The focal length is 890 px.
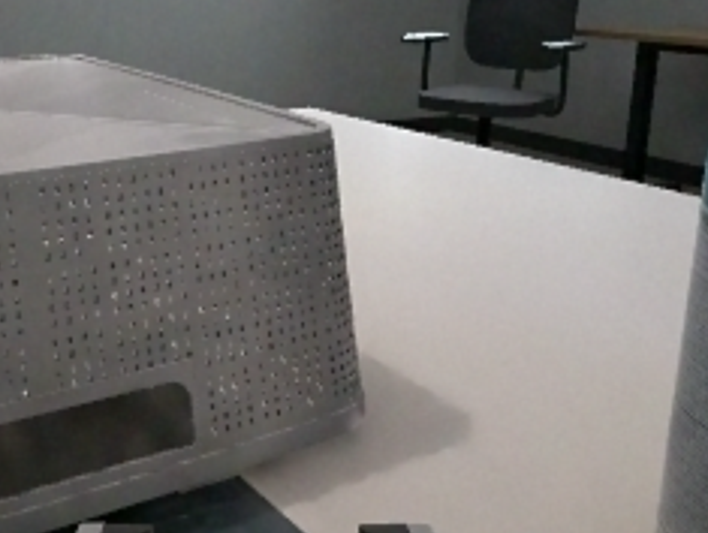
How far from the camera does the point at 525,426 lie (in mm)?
405

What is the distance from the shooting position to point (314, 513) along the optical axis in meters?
0.33

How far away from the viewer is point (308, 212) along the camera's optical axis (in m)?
0.35

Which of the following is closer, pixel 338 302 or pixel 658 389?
pixel 338 302

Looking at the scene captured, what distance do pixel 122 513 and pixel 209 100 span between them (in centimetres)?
19.5

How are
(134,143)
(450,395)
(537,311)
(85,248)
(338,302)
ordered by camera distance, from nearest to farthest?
(85,248)
(134,143)
(338,302)
(450,395)
(537,311)

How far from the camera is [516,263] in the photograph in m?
0.62

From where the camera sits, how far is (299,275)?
1.160ft

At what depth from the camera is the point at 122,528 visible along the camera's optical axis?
181mm

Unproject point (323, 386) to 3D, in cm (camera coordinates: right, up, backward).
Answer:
(-1.3, -4.9, -37.4)

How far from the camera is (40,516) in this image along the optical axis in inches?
11.89

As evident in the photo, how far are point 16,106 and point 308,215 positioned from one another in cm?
15.3

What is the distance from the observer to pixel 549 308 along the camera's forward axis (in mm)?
543

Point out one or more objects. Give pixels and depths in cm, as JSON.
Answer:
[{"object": "gray basket", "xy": [239, 251], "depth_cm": 33.2}]

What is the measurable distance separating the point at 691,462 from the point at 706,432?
1.1cm

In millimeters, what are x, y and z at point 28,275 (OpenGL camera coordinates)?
(-106, -3, -282)

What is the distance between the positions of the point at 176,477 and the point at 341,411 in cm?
8.0

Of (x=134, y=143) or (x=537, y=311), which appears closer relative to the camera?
(x=134, y=143)
